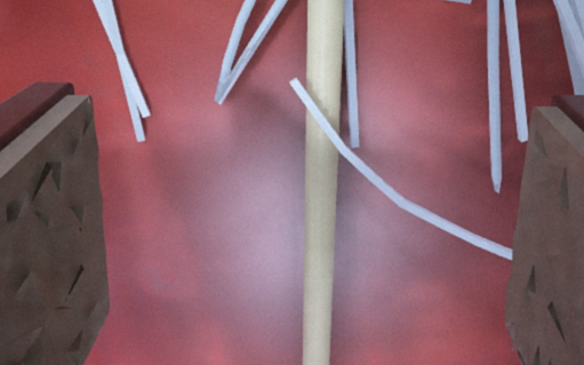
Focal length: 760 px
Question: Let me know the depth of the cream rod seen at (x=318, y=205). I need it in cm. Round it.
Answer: Its depth is about 12 cm.

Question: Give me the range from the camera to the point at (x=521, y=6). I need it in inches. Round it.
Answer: About 4 in.

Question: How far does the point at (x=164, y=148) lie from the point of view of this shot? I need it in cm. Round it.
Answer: Roughly 12 cm from the viewpoint.

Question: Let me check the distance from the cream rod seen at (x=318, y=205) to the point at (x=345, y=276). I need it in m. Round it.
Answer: They're about 0.02 m apart.

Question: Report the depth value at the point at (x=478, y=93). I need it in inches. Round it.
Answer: That's 4 in.

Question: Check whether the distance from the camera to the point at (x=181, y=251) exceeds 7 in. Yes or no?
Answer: No

